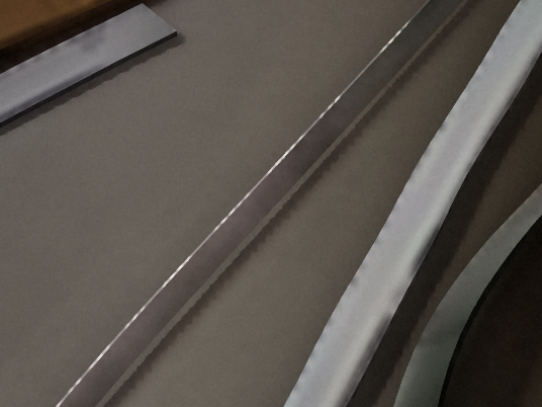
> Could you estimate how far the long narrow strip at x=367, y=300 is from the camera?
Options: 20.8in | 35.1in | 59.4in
20.8in
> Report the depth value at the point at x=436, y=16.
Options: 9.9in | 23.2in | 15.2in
23.2in
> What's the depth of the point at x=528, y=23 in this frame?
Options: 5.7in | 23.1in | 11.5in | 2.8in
23.1in
